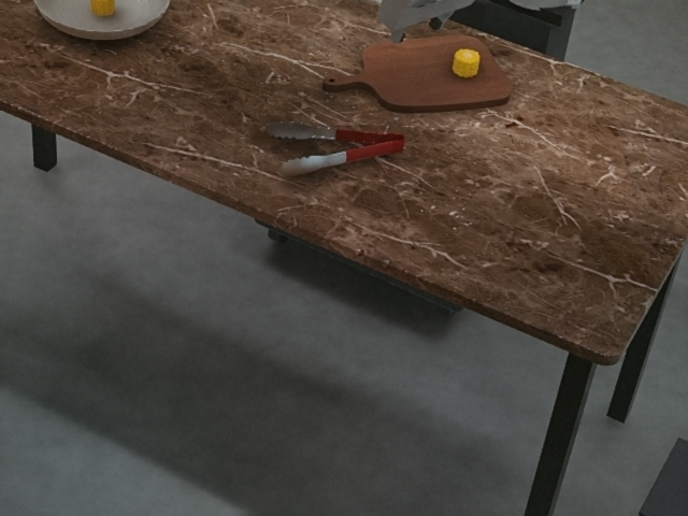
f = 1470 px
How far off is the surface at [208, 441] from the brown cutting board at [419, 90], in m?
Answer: approx. 0.85 m
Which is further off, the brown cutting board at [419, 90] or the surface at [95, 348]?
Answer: the surface at [95, 348]
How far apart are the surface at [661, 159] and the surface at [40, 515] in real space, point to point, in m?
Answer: approx. 1.32 m
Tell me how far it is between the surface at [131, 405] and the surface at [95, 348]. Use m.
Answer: approx. 0.18 m
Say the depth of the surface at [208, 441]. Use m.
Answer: approx. 2.95 m
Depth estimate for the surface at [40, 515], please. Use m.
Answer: approx. 2.78 m
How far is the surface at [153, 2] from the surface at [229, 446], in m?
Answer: approx. 0.89 m
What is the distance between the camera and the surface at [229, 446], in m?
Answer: approx. 2.95 m
